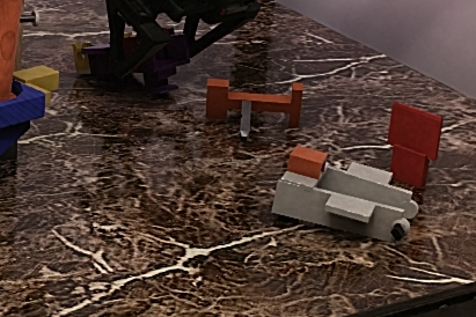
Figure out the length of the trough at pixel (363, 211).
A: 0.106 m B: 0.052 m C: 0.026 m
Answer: A
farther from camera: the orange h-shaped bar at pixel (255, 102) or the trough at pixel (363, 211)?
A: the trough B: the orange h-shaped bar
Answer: B
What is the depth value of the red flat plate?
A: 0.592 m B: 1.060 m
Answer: B
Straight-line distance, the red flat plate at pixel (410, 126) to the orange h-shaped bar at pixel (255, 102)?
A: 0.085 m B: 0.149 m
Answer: B
